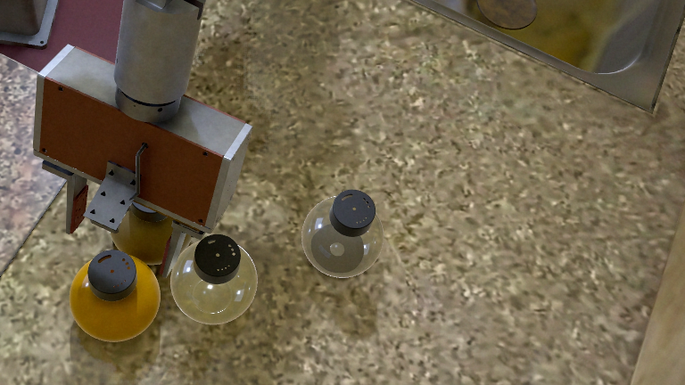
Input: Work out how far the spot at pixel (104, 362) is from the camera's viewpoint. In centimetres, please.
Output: About 87.7 centimetres.
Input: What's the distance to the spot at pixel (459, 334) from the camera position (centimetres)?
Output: That's 95.0 centimetres.
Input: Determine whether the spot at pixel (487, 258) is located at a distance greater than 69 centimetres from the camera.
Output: yes
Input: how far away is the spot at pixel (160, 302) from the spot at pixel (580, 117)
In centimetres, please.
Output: Around 52.6 centimetres.
